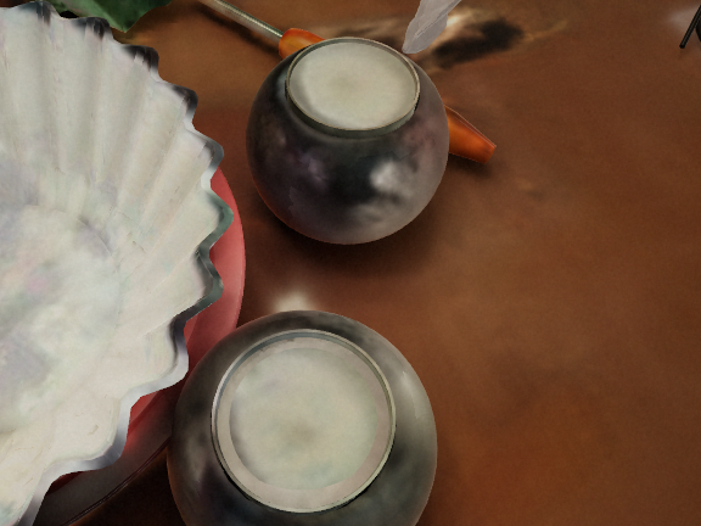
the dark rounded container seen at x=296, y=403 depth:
13.2 cm
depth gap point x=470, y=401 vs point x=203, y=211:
4.9 cm
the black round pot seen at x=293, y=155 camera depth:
17.6 cm
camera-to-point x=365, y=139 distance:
17.4 cm
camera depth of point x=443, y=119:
19.0 cm
